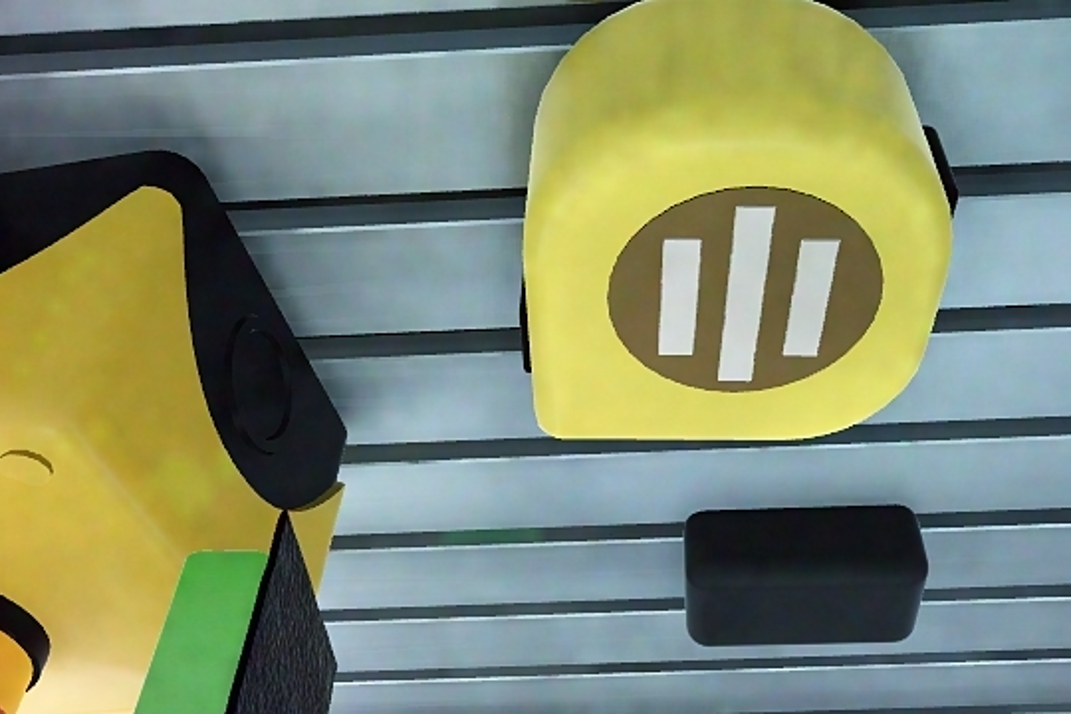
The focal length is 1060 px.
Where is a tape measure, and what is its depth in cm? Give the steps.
Pixel: (707, 165)
Edges: (526, 220), (951, 220)
Apparent span = 951 - 526 = 425 px
Physical span ≈ 5.2 cm
Distance from the camera = focal length × physical span / apparent span = 1060 × 5.2 / 425 = 13.0 cm
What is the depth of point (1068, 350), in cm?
19.2
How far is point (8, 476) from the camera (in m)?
0.125
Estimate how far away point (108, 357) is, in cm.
13.0
